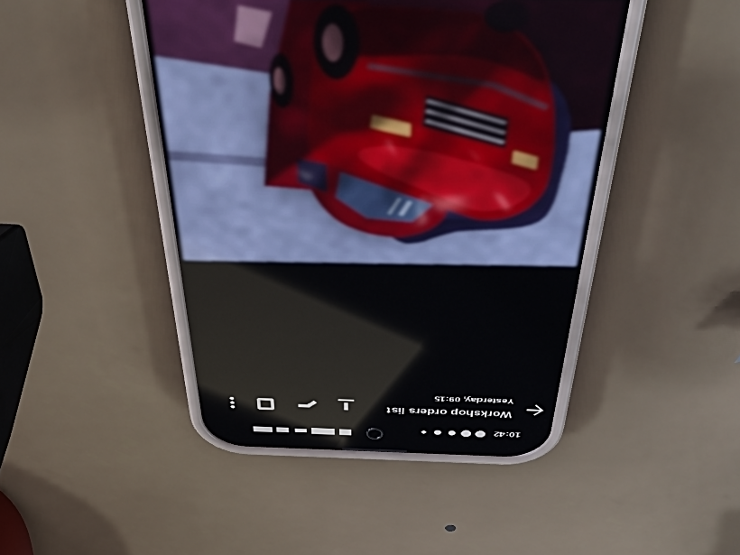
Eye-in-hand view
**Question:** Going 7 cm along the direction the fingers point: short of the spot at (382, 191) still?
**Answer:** no

